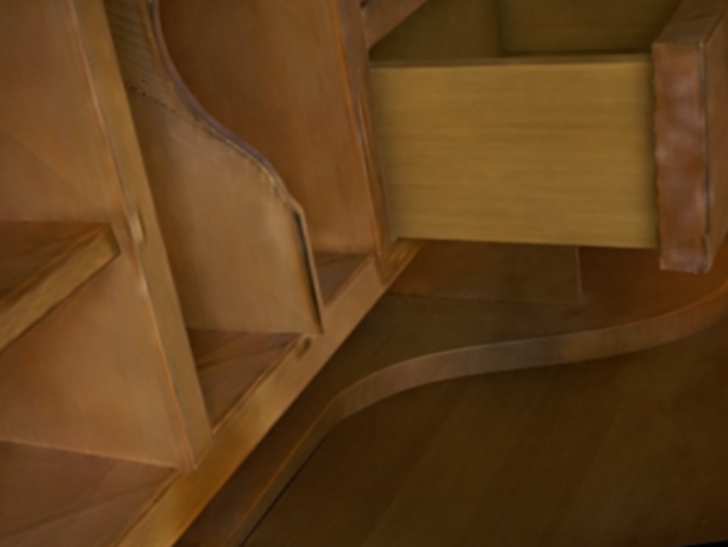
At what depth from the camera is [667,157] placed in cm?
45.4

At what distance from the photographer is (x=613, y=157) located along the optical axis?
0.467m

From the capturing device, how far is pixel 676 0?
2.049 feet

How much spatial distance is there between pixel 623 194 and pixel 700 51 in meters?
0.059

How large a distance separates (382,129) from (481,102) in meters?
0.041

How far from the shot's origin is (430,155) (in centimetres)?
49.7

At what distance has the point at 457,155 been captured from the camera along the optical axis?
0.492 m

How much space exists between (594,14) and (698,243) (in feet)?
0.696

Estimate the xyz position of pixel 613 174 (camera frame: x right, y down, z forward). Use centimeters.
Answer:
(8.6, -3.4, 47.0)

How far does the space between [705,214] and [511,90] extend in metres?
0.079

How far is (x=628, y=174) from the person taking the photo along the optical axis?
46.8 cm

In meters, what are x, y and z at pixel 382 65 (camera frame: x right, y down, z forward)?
(0.006, -0.076, 0.493)

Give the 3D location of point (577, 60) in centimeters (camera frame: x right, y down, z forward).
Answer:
(7.2, -7.2, 46.2)

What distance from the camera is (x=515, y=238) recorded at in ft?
1.632

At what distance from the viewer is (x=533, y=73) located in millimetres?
466

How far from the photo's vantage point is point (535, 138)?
1.563ft
